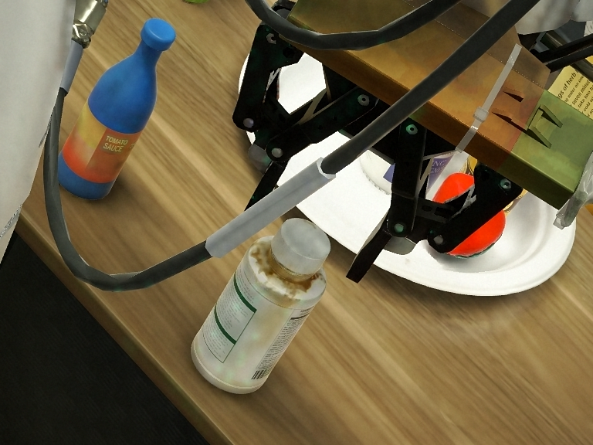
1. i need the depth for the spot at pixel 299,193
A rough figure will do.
54 centimeters
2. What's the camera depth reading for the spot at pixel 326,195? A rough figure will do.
122 centimeters
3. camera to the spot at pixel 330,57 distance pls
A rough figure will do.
85 centimeters
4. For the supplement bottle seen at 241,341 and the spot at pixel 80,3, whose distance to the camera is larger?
The supplement bottle seen at 241,341
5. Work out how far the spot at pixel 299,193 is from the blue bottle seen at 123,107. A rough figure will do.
55 centimeters
